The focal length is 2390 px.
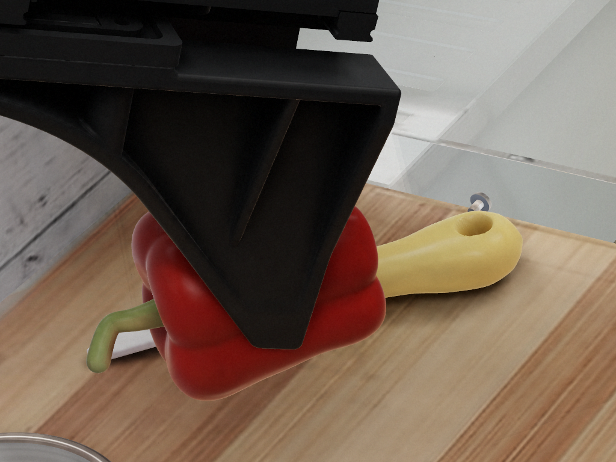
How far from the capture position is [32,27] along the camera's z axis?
494mm

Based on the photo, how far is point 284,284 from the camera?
1.832 ft

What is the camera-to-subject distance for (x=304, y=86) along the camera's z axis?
1.681 feet

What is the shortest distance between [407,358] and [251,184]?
0.532 feet

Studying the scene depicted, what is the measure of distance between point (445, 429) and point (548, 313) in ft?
0.177

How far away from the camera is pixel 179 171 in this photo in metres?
0.534

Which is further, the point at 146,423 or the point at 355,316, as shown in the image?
the point at 146,423

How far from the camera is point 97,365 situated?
1.891 ft

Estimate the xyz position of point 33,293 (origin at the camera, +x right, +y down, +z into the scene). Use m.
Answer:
(-0.086, 0.020, 0.752)

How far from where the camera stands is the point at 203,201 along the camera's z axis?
540mm

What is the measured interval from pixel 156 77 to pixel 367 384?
200 millimetres

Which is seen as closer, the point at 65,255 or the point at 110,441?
the point at 110,441

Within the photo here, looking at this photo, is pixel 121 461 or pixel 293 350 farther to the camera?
pixel 121 461

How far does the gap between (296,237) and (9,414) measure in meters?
0.182

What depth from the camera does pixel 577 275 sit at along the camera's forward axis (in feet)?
2.288

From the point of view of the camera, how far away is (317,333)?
22.61 inches

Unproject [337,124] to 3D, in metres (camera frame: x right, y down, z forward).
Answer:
(0.007, -0.024, 0.540)
